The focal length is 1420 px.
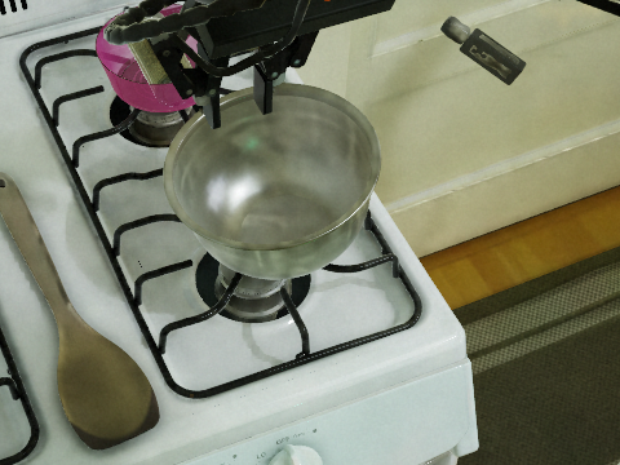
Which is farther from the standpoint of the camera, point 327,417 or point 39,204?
point 39,204

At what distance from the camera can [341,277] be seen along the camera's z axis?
1.255 m

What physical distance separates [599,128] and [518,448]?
23.14 inches

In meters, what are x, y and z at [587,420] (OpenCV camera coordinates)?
(0.436, 0.296, 2.229)

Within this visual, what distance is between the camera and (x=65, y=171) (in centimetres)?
129.8

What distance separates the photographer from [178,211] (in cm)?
112.3

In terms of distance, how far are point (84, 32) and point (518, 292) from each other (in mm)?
1169

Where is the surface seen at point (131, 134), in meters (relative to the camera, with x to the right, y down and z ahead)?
(-0.182, -0.099, 1.440)

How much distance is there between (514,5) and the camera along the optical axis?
2.074 m

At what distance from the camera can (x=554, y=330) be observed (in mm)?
2341

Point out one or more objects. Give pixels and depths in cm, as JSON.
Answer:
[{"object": "metal container", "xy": [283, 196], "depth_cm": 123.8}, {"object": "stove grate", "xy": [162, 217], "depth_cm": 122.3}, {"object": "wooden spoon", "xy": [106, 389], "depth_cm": 113.0}]

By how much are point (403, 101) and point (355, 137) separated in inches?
37.39

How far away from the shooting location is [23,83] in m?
1.373

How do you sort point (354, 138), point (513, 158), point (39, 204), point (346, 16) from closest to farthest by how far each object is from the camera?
point (346, 16) < point (354, 138) < point (39, 204) < point (513, 158)

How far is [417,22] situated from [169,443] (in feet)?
3.419

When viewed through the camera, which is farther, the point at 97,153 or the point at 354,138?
the point at 97,153

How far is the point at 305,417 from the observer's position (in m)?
1.153

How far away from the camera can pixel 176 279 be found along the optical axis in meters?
1.246
